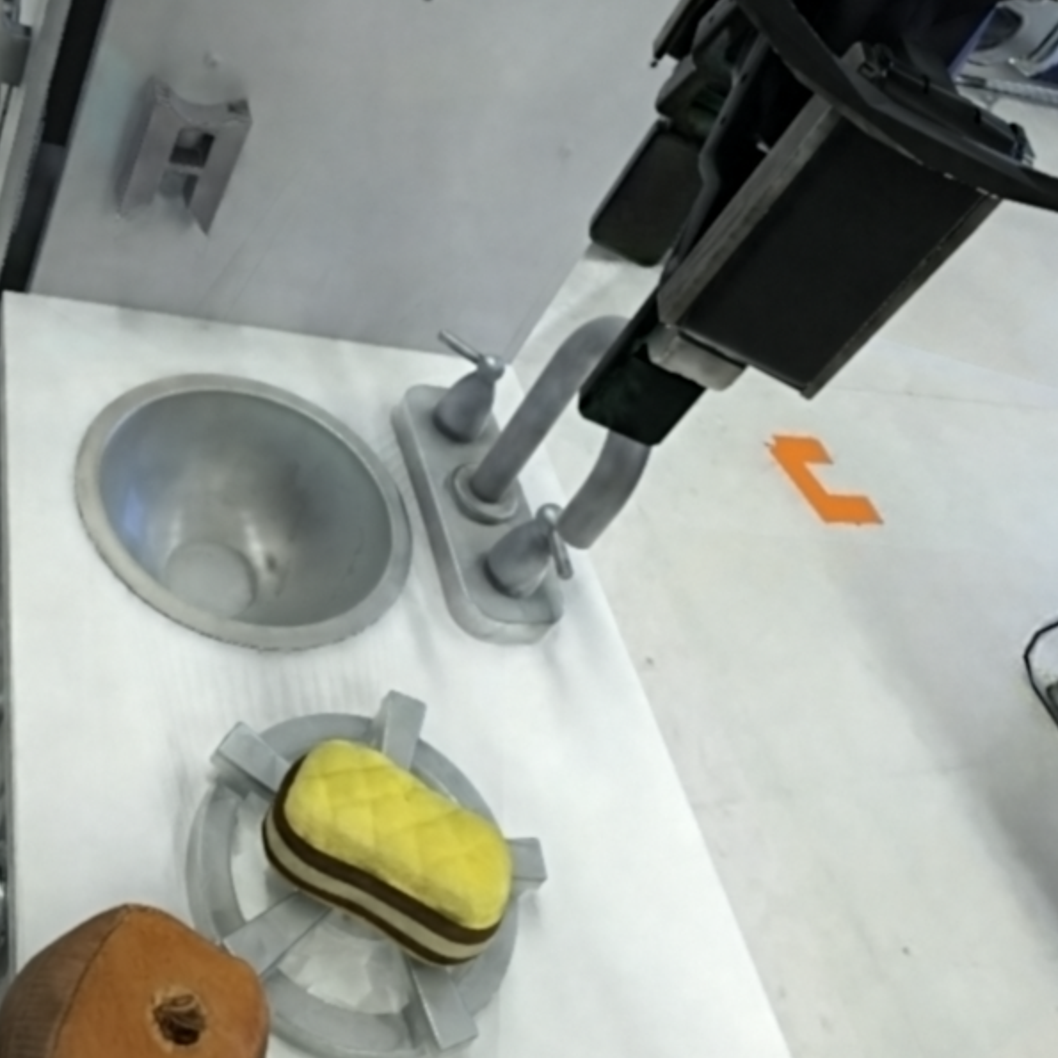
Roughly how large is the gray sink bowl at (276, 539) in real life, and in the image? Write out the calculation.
Physical span ~ 16.5 cm
Edge pixels: (85, 433), (401, 591)
Span in the image = sqrt((401 - 85)**2 + (591 - 433)**2) = 353 px
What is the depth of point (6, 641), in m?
0.478
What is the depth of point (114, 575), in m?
0.514
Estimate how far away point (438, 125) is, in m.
0.597
